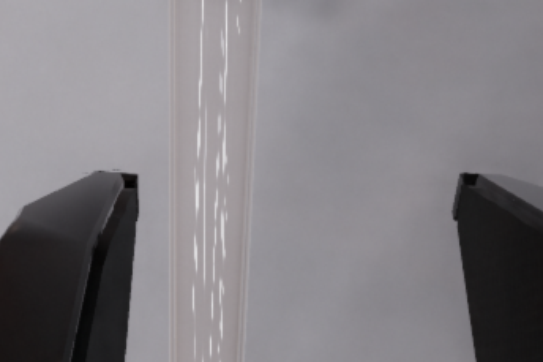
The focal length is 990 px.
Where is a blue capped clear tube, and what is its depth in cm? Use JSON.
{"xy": [199, 143], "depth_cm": 13.8}
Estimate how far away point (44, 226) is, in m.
0.080
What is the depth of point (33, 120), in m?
0.156
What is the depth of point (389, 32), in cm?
14.3
